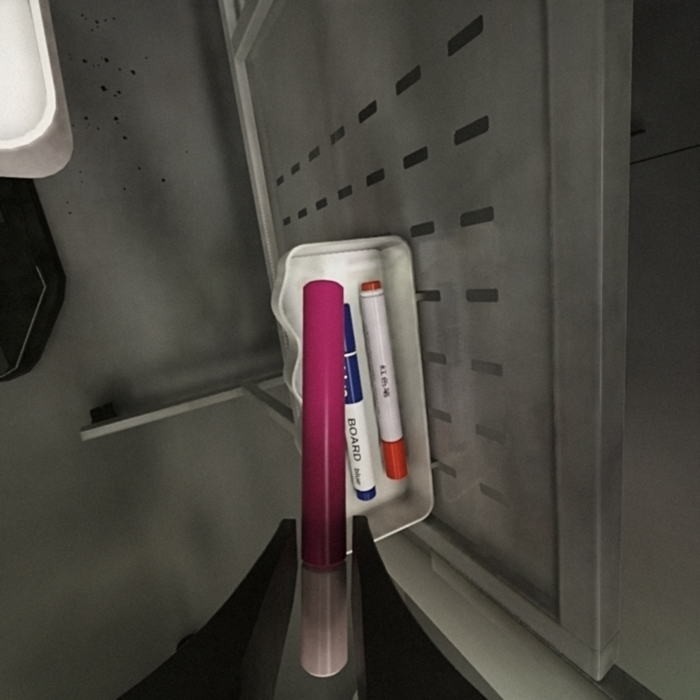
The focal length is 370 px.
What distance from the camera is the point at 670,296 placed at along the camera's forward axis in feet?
1.29

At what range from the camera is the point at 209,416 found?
786 millimetres

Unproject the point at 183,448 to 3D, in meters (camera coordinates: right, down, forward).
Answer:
(-0.345, 0.205, 0.767)

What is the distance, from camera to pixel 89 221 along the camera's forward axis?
64.4 cm

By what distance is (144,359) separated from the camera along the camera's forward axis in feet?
2.33

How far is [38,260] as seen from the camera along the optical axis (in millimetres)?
596

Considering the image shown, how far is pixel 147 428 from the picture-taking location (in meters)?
0.73

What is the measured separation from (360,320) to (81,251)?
632 mm

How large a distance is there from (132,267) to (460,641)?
3.241ft

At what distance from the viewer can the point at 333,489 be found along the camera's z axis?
0.396 ft

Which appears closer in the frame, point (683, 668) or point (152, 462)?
point (683, 668)

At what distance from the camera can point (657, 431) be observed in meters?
0.43

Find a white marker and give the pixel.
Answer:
(387, 408)

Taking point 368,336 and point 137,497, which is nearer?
point 368,336

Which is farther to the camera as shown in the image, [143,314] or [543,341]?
[143,314]

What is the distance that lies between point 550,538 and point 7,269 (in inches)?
29.98

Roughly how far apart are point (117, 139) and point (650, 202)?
0.80 meters

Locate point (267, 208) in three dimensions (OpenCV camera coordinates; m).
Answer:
(-0.092, -0.158, 0.415)
